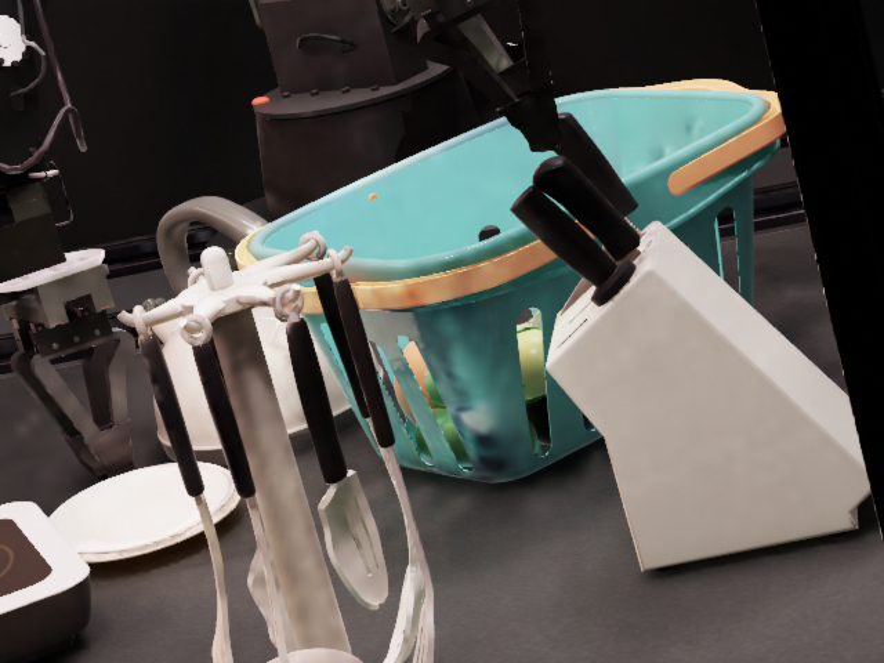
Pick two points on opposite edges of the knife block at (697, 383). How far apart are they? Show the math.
Physical size ≈ 13.6 cm
Edges: (638, 257), (774, 545)
Apparent size = √((774 − 638)² + (545 − 257)²) = 318 px
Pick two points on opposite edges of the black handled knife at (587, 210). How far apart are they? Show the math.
Physical size ≈ 1.5 cm
Edges: (578, 220), (603, 196)
Apparent size = √((603 − 578)² + (220 − 196)²) = 35 px
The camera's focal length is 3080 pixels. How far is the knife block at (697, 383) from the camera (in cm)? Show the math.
Distance from the camera = focal length × physical size / apparent size = 3080 × 13.6 / 318 = 131.7 cm
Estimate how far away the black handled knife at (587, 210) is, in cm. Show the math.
Distance from the camera = focal length × physical size / apparent size = 3080 × 1.5 / 35 = 132.0 cm
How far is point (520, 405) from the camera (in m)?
1.44
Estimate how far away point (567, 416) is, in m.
1.46
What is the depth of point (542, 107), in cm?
124.2
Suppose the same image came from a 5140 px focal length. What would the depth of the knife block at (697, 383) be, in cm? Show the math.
Distance from the camera = focal length × physical size / apparent size = 5140 × 13.6 / 318 = 219.8 cm
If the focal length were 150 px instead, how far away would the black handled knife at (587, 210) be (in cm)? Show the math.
Distance from the camera = focal length × physical size / apparent size = 150 × 1.5 / 35 = 6.4 cm
